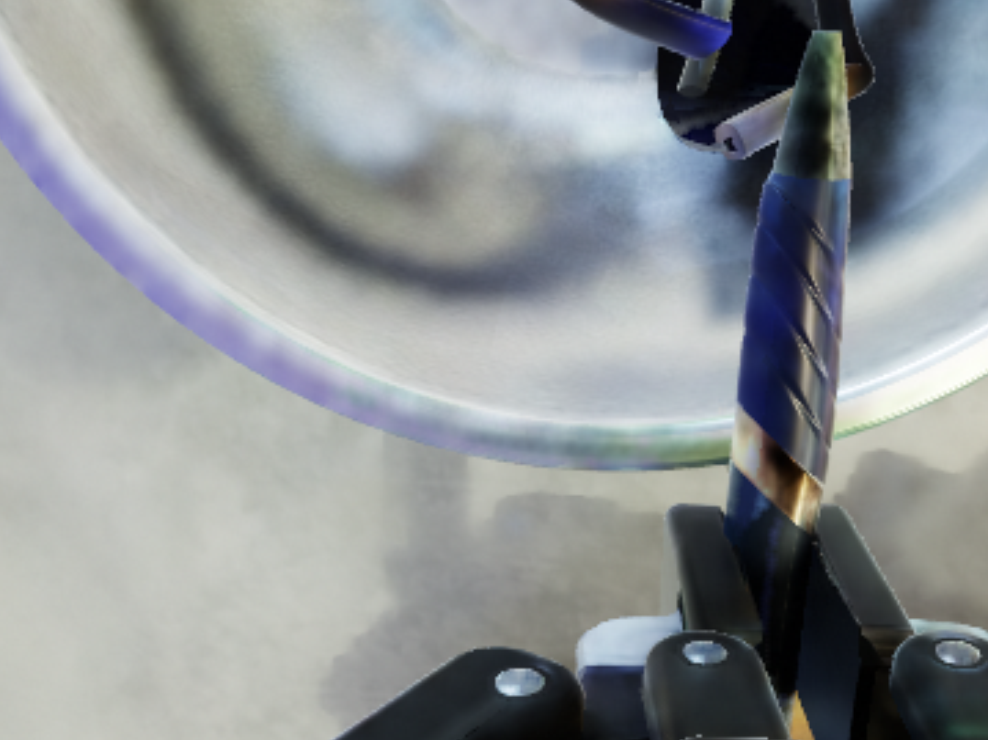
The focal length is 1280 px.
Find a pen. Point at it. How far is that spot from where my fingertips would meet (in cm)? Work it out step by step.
Where the fingertips would meet: at (746, 582), depth ≈ 17.1 cm
Pen: at (777, 367), depth ≈ 14.3 cm
Ahead = object depth − fingertip depth = 14.3 − 17.1 = -2.8 cm
Right of the fingertips ≈ 0.0 cm
Down from the fingertips ≈ -2.7 cm
Total distance = √(ahead² + right² + down²) = √((-2.8)² + 0.0² + (-2.7)²) = 3.9 cm
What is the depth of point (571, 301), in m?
0.218
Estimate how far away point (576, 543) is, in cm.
26.4
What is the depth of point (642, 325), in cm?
21.3
